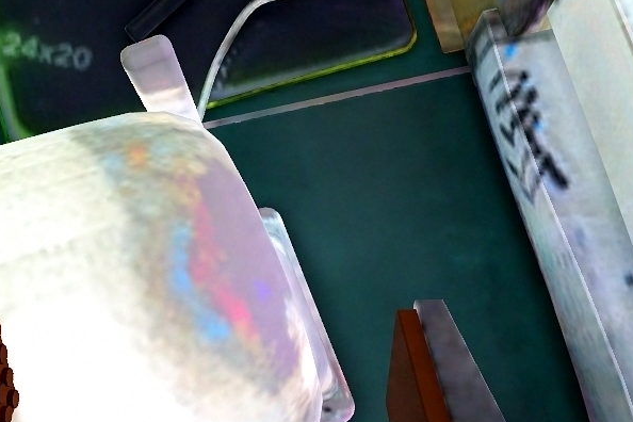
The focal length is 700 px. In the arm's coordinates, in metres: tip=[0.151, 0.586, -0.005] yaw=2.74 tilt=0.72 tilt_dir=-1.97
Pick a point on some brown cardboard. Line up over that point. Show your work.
Brown cardboard: pixel (452, 34)
Spot straight below the gripper: (211, 337)
Offset right in the picture ≈ 0.095 m
Offset up in the picture ≈ 0.151 m
Picture right, in the arm's axes = (cos(yaw), sin(yaw)) = (cos(2.74), sin(2.74)) = (-0.920, 0.391)
Picture up, in the arm's axes = (-sin(yaw), cos(yaw)) = (-0.391, -0.920)
Move = offset right × picture right + offset up × picture up = 0.095 × (-0.920, 0.391) + 0.151 × (-0.391, -0.920) = (-0.146, -0.102) m
Target = tip + move = (0.151, 0.586) + (-0.146, -0.102) = (0.005, 0.484) m
Distance to move = √((-0.146)² + (-0.102)²) = 0.178 m
Lined up before moving (within 0.02 m)? 0.178 ≥ 0.02, so no
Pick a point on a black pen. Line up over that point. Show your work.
Black pen: pixel (135, 29)
Spot straight below the gripper: (211, 337)
Offset right in the picture ≈ -0.049 m
Offset up in the picture ≈ 0.150 m
Picture right, in the arm's axes = (cos(yaw), sin(yaw)) = (cos(2.74), sin(2.74)) = (-0.920, 0.391)
Picture up, in the arm's axes = (-sin(yaw), cos(yaw)) = (-0.391, -0.920)
Move = offset right × picture right + offset up × picture up = -0.049 × (-0.920, 0.391) + 0.150 × (-0.391, -0.920) = (-0.014, -0.157) m
Target = tip + move = (0.151, 0.586) + (-0.014, -0.157) = (0.137, 0.429) m
Distance to move = √((-0.014)² + (-0.157)²) = 0.158 m
Lined up before moving (within 0.02 m)? 0.158 ≥ 0.02, so no
